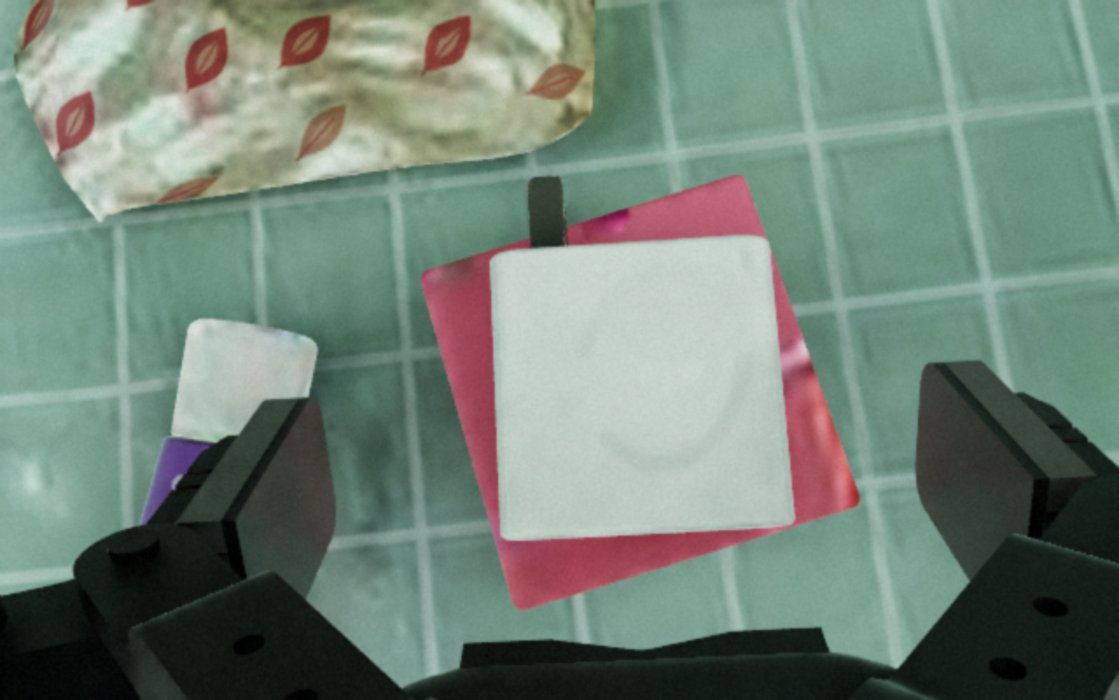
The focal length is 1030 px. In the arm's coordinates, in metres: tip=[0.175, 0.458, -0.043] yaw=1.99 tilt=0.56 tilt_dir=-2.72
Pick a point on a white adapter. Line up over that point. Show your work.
White adapter: at (590, 371)
Where the gripper would land: (618, 439)
Offset right in the image ≈ -0.005 m
Offset up in the image ≈ 0.012 m
Image right, in the arm's axes = (cos(yaw), sin(yaw)) = (cos(1.99), sin(1.99)) = (-0.407, 0.913)
Image up, in the arm's axes = (-sin(yaw), cos(yaw)) = (-0.913, -0.407)
Move = offset right · image right + offset up · image up = -0.005 · (-0.407, 0.913) + 0.012 · (-0.913, -0.407) = (-0.009, -0.009) m
Goal = tip + move = (0.175, 0.458) + (-0.009, -0.009) = (0.166, 0.449) m
Length of the move = √((-0.009)² + (-0.009)²) = 0.013 m
Lined up before moving (within 0.02 m)? 0.013 < 0.02, so yes
